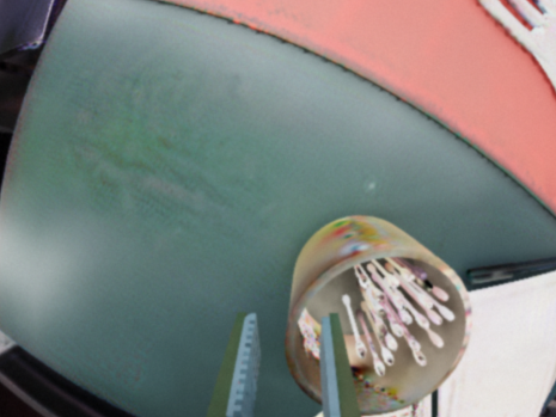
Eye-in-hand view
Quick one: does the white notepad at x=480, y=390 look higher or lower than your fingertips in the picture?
lower
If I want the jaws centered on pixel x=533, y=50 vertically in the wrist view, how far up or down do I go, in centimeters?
14.4 centimetres up
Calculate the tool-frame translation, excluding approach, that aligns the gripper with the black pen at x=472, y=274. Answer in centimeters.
12.0 centimetres to the right; 1.4 centimetres down
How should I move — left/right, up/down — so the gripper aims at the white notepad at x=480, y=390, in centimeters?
15.4 centimetres to the right; 11.4 centimetres down
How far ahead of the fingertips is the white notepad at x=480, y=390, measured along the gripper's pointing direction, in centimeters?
around 3.8 centimetres
